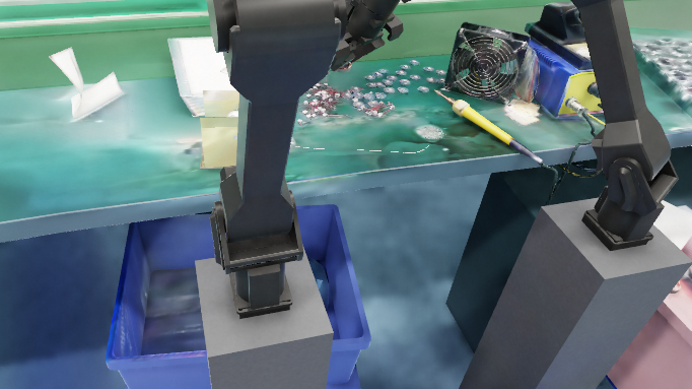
need width of the black fume extractor fan at column 483, row 65
Options: 4.8 inches | 2.7 inches
4.8 inches

How far back from the lens is the yellow soldering iron at column 465, row 107?
Options: 23.4 inches | 36.6 inches | 57.2 inches | 15.0 inches
36.6 inches

distance camera the black fume extractor fan at column 483, row 65
Options: 253.4 inches | 71.5 inches | 134.6 inches | 37.9 inches
37.9 inches

